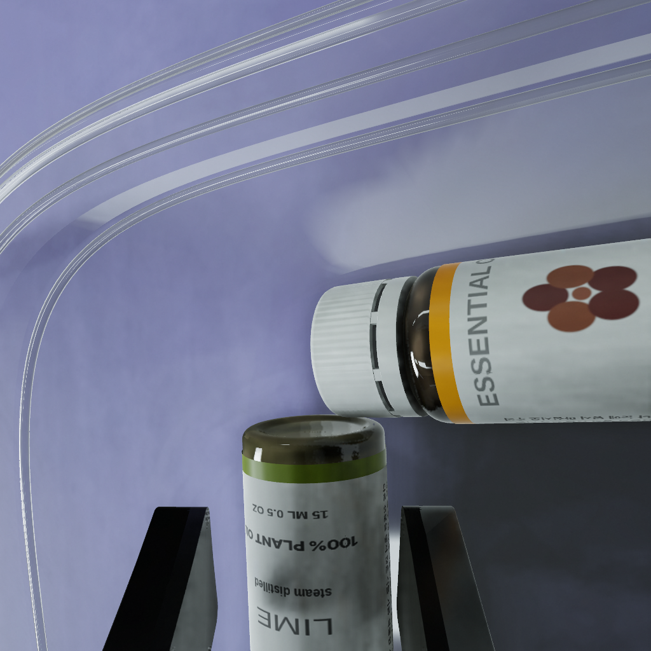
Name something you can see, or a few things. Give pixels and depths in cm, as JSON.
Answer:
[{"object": "white cylindrical container", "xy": [467, 367], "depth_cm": 8.5}]

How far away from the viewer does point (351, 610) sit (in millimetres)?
98

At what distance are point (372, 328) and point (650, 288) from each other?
0.116 ft

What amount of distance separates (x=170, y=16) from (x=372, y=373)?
3.63 inches

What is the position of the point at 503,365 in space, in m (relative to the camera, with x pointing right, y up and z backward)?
(0.022, -0.005, -0.083)

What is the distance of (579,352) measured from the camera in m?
0.078

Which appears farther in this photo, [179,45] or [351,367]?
[179,45]

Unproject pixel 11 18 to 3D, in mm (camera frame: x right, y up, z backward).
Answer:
(-75, 73, -156)

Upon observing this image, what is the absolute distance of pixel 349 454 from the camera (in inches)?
3.85

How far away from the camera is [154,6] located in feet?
0.451

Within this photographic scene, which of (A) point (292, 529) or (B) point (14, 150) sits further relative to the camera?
(B) point (14, 150)

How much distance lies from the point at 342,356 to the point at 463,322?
1.8cm

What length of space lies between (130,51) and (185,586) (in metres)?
0.112

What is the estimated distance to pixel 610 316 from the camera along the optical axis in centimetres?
7.7

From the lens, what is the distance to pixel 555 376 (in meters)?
0.080

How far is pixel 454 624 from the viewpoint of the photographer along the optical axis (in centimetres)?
7.4

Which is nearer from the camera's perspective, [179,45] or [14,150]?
[179,45]

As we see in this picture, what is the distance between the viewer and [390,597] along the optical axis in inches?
4.15
